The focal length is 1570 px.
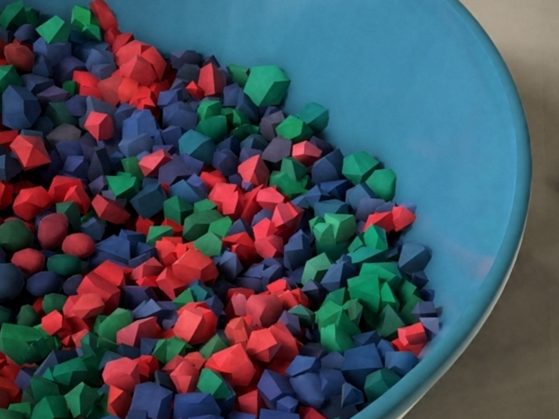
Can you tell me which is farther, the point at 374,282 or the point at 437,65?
the point at 437,65

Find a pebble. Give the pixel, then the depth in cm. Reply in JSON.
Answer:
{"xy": [2, 277], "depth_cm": 27.3}

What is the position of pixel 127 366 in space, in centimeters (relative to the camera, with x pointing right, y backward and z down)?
(-2.3, -24.1, 2.4)

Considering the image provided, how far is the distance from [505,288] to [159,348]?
0.098m

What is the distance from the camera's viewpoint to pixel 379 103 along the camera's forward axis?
0.989ft

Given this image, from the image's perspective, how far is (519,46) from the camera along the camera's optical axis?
0.390m

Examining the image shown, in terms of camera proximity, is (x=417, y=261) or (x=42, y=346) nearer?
(x=42, y=346)

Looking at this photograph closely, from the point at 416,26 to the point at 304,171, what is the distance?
3.5cm

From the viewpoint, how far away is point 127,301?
0.276m

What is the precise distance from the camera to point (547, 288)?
0.324 metres

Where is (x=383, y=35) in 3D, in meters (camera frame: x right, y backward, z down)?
(0.020, -0.301, -0.033)

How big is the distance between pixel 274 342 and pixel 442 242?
43 millimetres

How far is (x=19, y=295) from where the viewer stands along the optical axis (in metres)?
0.276

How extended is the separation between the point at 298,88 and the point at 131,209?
0.042 m

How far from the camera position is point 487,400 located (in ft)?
0.986

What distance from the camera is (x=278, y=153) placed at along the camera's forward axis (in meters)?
0.306

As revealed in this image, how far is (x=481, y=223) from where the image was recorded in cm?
25.9

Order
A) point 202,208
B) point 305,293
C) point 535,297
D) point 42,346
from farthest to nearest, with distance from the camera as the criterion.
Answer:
point 535,297 → point 202,208 → point 305,293 → point 42,346
